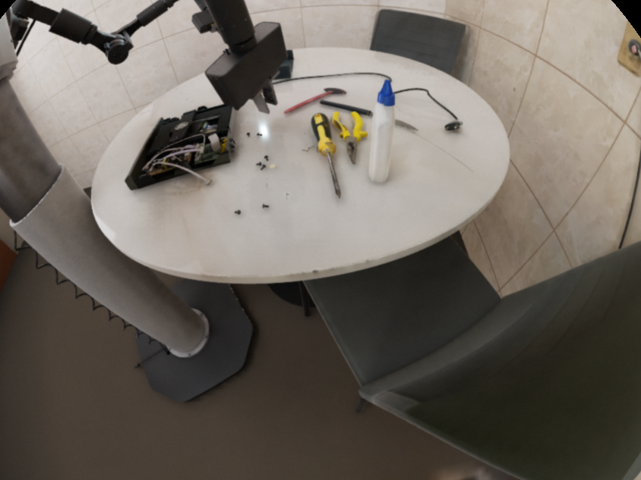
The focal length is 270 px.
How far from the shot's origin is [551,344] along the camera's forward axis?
20.6cm

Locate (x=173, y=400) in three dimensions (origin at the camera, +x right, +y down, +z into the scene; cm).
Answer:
(-57.7, 62.2, 82.4)

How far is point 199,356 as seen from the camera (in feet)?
2.96

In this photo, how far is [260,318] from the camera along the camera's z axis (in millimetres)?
1038

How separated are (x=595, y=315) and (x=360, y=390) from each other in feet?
1.32

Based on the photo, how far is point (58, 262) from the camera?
0.39 meters

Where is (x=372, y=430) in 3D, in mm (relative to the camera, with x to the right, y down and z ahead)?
(182, 642, 754)

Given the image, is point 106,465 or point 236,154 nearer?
point 236,154

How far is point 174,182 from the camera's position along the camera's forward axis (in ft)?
1.34

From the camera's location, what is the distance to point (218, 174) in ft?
1.33

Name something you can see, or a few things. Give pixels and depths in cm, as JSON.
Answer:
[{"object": "grey chair", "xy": [591, 364], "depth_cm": 12.5}, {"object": "white glue bottle", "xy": [380, 150], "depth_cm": 32.1}, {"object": "yellow handled pliers", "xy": [349, 142], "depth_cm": 41.5}]

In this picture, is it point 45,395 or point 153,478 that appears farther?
point 45,395

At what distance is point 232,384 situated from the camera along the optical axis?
0.88 metres

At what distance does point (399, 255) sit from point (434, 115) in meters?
0.37

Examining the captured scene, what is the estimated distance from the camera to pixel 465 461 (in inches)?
24.93

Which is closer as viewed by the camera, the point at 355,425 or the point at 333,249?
the point at 333,249

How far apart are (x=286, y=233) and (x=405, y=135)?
0.29 m

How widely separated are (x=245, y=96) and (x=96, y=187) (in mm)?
386
